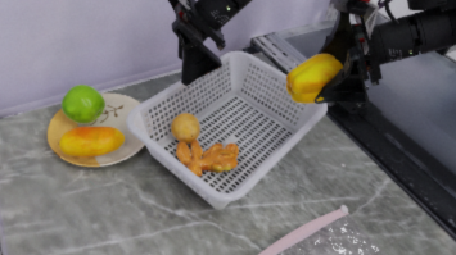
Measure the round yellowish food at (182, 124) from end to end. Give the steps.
Actual size ~ 5.8 cm
Edge pixels: (175, 117), (196, 138)
Size in the image = sqrt((196 - 175)**2 + (138 - 117)**2) = 30 px
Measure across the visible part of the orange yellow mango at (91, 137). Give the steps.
Actual size ~ 5.5 cm
Edge pixels: (91, 127), (91, 156)
Size in the image = 156 - 127 = 29 px
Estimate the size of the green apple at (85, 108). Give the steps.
Actual size ~ 7.7 cm
Edge pixels: (68, 91), (96, 119)
Size in the image = sqrt((96 - 68)**2 + (119 - 91)**2) = 40 px
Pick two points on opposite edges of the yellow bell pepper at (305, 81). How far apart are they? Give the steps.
Actual size ~ 8.9 cm
Edge pixels: (292, 98), (328, 53)
Size in the image = sqrt((328 - 292)**2 + (98 - 53)**2) = 58 px
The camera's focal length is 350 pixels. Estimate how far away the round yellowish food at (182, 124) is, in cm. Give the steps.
Depth = focal length * actual size / size in the image = 350 * 5.8 / 30 = 67.7 cm
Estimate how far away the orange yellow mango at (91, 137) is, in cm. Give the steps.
Depth = focal length * actual size / size in the image = 350 * 5.5 / 29 = 66.4 cm
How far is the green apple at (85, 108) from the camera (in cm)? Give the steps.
Depth = focal length * actual size / size in the image = 350 * 7.7 / 40 = 67.4 cm
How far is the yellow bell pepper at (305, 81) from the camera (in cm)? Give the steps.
Depth = focal length * actual size / size in the image = 350 * 8.9 / 58 = 53.7 cm
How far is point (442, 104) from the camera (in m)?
0.963
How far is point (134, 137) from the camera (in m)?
0.742
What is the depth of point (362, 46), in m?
0.466
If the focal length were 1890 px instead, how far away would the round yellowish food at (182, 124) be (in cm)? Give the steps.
Depth = focal length * actual size / size in the image = 1890 * 5.8 / 30 = 365.4 cm
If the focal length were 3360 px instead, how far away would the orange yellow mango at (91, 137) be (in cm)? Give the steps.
Depth = focal length * actual size / size in the image = 3360 * 5.5 / 29 = 637.2 cm
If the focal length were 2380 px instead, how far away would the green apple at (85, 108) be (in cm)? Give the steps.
Depth = focal length * actual size / size in the image = 2380 * 7.7 / 40 = 458.1 cm
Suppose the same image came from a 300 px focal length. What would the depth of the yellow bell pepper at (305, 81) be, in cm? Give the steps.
Depth = focal length * actual size / size in the image = 300 * 8.9 / 58 = 46.0 cm
